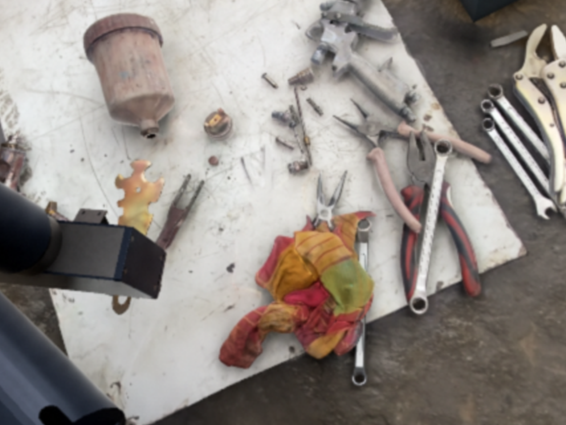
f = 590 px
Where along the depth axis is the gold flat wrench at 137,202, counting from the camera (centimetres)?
Its depth is about 62.0 centimetres.
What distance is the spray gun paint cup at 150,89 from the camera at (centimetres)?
Depth: 68.7 centimetres.
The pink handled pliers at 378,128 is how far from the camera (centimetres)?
Estimated at 68.8 centimetres.
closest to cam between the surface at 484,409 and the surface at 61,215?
Closer: the surface at 484,409
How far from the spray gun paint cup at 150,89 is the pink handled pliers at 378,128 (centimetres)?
They're about 27.2 centimetres apart.
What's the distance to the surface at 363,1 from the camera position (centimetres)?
Maybe 72.6 centimetres.
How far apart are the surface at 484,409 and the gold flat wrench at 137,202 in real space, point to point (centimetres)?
That's roughly 42.2 centimetres.
